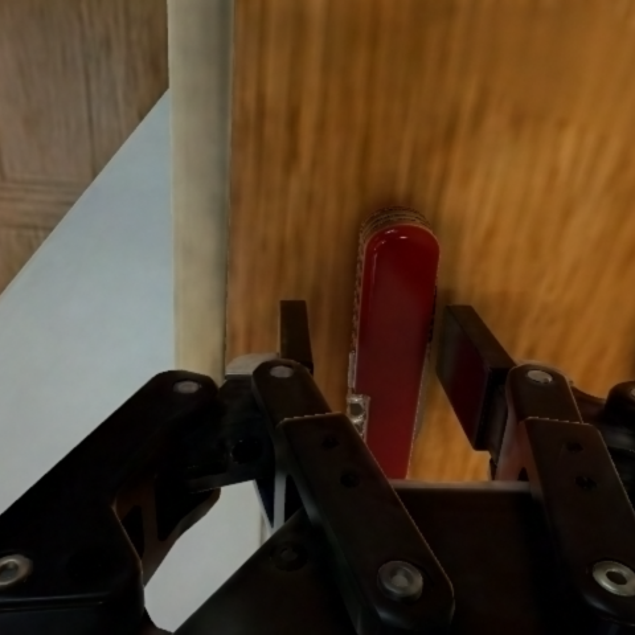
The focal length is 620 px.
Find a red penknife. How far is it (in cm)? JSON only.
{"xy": [385, 398], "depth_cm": 17.4}
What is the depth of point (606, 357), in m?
0.190
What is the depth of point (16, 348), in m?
0.269
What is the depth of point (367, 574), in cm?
7.3
